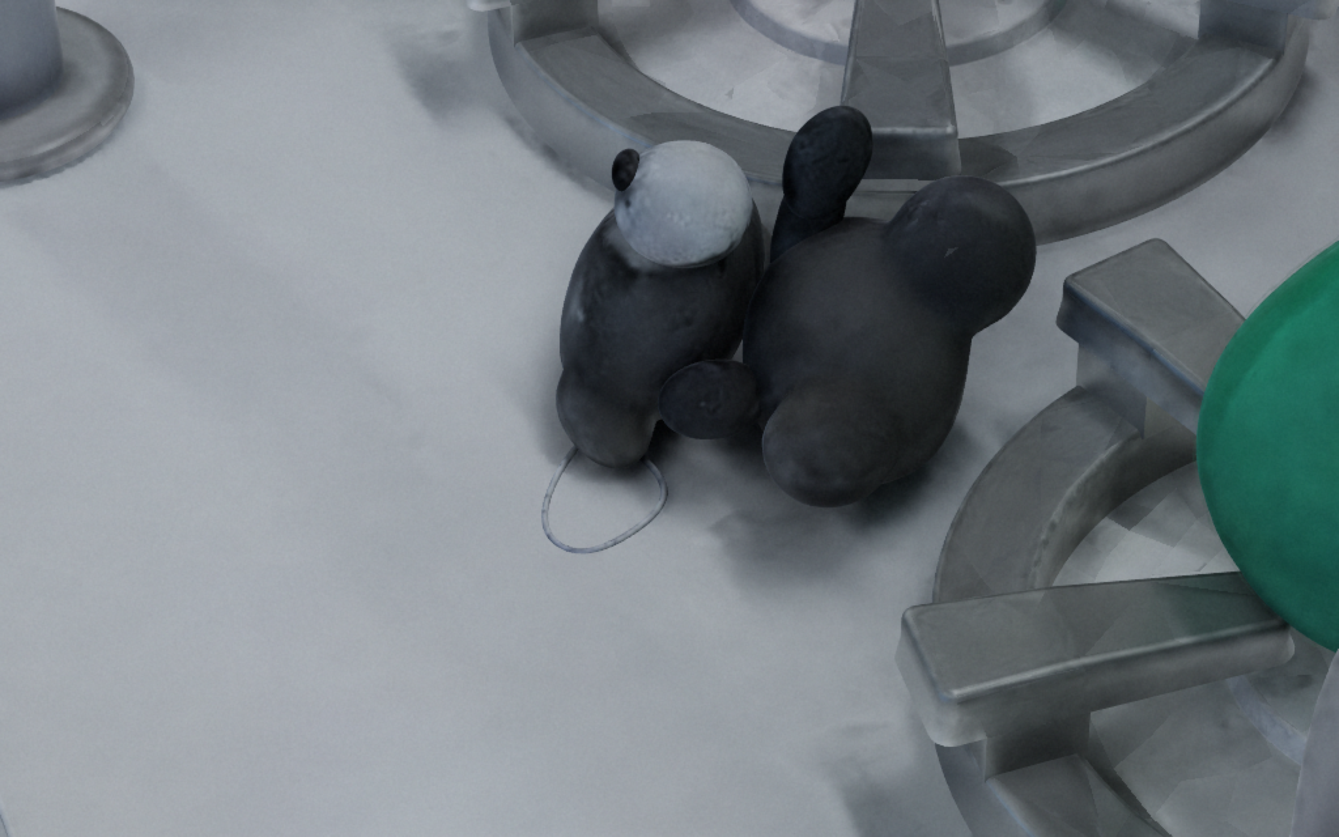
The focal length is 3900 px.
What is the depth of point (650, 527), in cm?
53.2
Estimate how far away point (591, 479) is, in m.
0.54
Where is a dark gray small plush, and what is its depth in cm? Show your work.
Position in the image: (840, 302)
Endpoints: (561, 357), (1034, 270)
Size in pixels = √((1034 − 561)² + (357 − 270)²) = 481 px
Actual size ≈ 6.7 cm
Depth = focal length × actual size / size in pixels = 3900 × 6.7 / 481 = 54.3 cm
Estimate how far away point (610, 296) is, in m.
0.53
